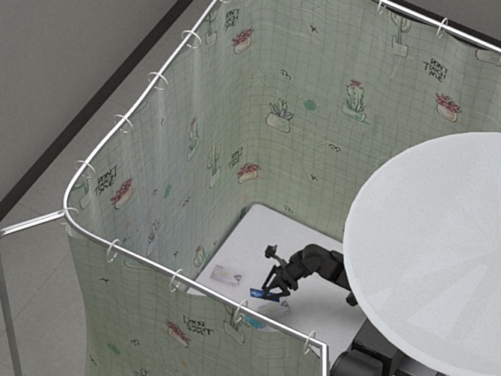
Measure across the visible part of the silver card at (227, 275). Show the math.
Physical span ≈ 8.5 cm
Edges: (213, 271), (239, 279)
Span in pixels = sqrt((239 - 213)^2 + (279 - 271)^2) = 27 px
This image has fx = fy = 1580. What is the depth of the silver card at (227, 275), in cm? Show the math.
Depth = focal length * physical span / span in pixels = 1580 * 8.5 / 27 = 497.4 cm
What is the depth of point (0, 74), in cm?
525.8
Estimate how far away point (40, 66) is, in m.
5.487
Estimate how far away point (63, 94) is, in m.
5.745
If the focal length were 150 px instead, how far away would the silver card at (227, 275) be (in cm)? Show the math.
Depth = focal length * physical span / span in pixels = 150 * 8.5 / 27 = 47.2 cm
